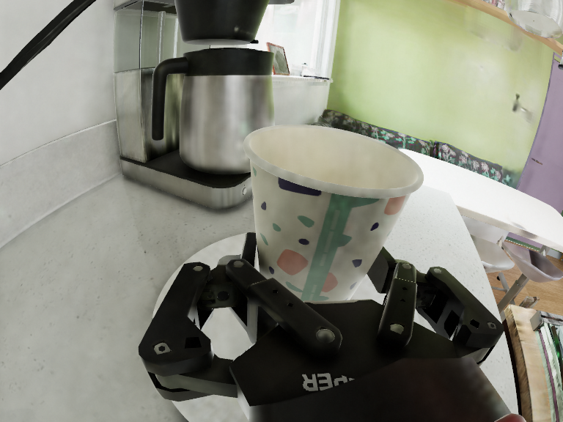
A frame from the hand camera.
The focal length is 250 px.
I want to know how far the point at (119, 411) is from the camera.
Approximately 4.2 inches.
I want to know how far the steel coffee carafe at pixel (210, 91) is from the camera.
Approximately 11.0 inches.
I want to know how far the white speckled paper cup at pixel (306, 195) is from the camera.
Approximately 3.5 inches.
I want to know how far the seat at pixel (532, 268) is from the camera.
Approximately 30.4 inches.
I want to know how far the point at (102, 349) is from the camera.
Approximately 5.7 inches.
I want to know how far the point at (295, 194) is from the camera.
Approximately 3.5 inches.
